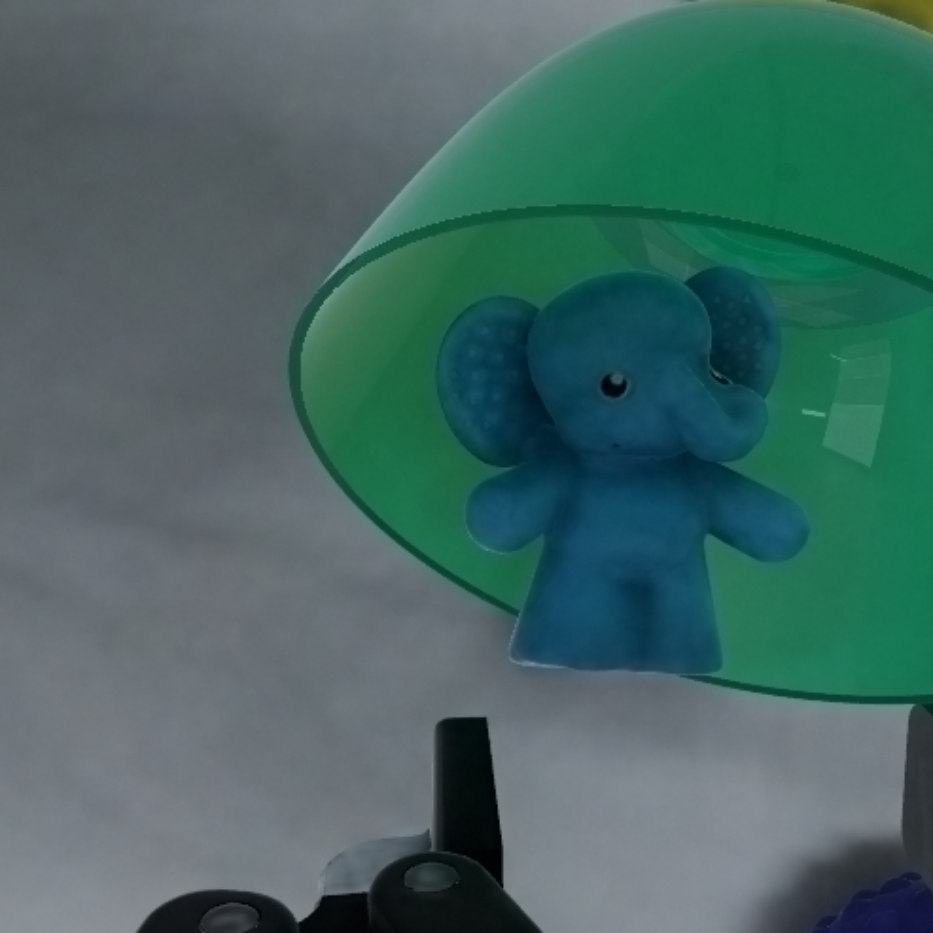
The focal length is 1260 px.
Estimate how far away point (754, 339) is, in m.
0.281
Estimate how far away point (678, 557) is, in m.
0.264
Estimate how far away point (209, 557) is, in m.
0.289
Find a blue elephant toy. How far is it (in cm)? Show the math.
Position in the image: (661, 364)
Edges: (596, 274), (655, 673)
Size in pixels = √((655 - 596)² + (673 - 274)²) = 403 px
Real size ≈ 8.3 cm
Distance from the camera = focal length · real size / size in pixels = 1260 · 8.3 / 403 = 26.0 cm
